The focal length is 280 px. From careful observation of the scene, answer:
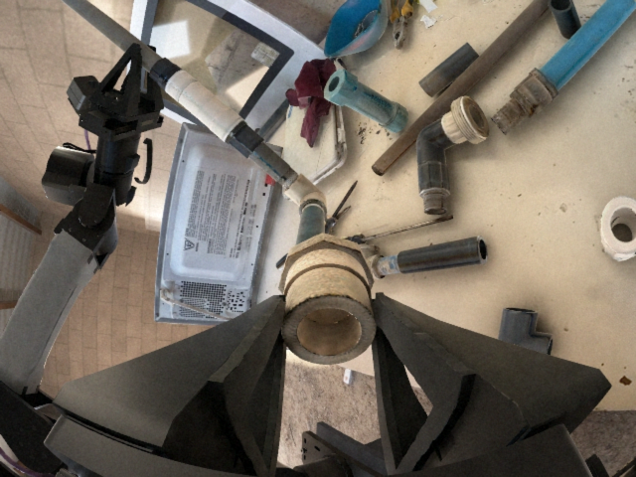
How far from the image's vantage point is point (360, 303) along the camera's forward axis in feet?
0.273

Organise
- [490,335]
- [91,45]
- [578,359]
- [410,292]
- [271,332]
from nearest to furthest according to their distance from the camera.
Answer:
[271,332]
[578,359]
[490,335]
[410,292]
[91,45]

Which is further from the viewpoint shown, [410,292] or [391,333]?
[410,292]

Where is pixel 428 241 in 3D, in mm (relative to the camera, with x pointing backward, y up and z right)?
(-299, -4, 126)

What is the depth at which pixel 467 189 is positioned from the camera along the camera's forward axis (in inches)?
10.37

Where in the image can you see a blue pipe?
(541, 89)

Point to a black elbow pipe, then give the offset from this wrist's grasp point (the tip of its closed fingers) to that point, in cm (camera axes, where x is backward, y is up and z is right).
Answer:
(435, 140), offset (-16.8, 13.2, 12.3)

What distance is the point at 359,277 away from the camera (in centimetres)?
10.0

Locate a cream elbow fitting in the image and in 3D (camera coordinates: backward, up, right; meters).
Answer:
[306, 193], at (-0.275, 0.045, -0.011)

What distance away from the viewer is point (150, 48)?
223mm

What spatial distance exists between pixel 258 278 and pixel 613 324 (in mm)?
701

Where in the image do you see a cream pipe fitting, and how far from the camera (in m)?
(337, 285), 0.087 m

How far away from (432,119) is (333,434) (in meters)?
0.471

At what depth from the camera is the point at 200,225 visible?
551 mm

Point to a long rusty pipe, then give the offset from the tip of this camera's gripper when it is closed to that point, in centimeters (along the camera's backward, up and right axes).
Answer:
(459,84), offset (-15.4, 20.2, 15.8)

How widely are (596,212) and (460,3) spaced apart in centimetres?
34.8

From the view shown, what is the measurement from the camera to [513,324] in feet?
0.573

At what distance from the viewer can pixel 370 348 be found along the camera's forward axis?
347 millimetres

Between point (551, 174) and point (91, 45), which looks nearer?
point (551, 174)

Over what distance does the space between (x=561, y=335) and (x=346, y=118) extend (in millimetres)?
463

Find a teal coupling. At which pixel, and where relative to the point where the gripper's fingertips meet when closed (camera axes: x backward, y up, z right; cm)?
[389, 114], offset (-23.2, 18.9, 9.0)

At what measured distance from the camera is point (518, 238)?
8.26 inches

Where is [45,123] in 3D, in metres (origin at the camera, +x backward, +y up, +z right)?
(-0.842, 0.594, -1.412)
